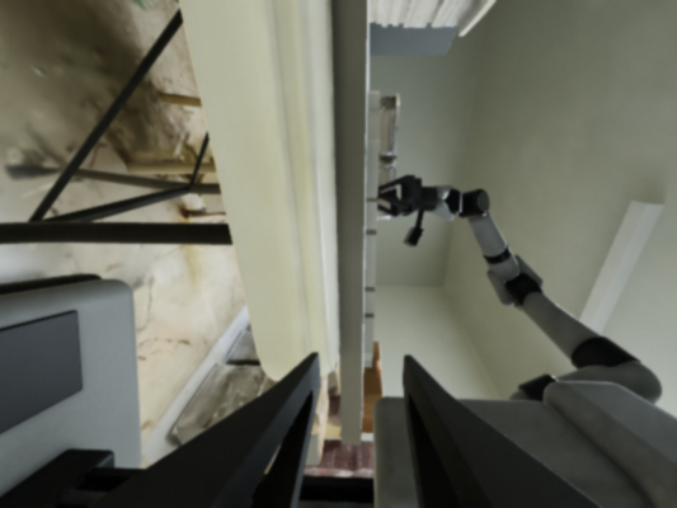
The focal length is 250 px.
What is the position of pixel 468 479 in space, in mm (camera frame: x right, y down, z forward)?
(24, 41, 44)

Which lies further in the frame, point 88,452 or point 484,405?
point 88,452

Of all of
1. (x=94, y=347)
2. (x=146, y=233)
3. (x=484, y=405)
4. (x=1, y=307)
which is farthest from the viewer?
(x=94, y=347)

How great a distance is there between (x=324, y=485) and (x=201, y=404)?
0.897 m

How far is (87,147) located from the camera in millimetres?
299

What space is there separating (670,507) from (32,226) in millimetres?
711

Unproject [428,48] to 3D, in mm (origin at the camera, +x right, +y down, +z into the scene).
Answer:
(576, -1263, 1495)

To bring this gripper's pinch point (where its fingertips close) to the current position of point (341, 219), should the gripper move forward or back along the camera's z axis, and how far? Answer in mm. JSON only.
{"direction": "forward", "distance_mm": 55}

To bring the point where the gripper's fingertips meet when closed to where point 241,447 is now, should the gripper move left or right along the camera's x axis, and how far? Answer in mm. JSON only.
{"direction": "left", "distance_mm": 30}

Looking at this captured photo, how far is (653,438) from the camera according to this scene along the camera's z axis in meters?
0.259

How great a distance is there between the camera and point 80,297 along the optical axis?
1.688 feet

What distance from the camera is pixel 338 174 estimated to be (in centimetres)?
15.6

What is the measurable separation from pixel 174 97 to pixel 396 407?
1.122m

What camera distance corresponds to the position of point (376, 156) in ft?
0.662

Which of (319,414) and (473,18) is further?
(319,414)

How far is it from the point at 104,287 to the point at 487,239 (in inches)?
33.68

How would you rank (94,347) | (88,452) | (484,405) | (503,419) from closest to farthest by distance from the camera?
1. (503,419)
2. (484,405)
3. (88,452)
4. (94,347)

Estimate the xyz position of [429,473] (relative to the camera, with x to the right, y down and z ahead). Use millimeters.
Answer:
(30, 69, 77)

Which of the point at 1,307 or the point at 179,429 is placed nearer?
the point at 1,307

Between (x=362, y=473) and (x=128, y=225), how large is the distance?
1524mm

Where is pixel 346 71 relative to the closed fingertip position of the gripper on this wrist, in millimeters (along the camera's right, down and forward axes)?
(-5, -148, 28)

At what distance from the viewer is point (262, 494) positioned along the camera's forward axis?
3.11 inches

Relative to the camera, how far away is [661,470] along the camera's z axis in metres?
0.229

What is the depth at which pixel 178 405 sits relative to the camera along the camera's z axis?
3.365 ft

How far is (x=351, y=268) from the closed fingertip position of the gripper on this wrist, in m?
0.076

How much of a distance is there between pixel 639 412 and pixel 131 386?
0.917m

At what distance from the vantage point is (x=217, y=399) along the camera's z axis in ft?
3.577
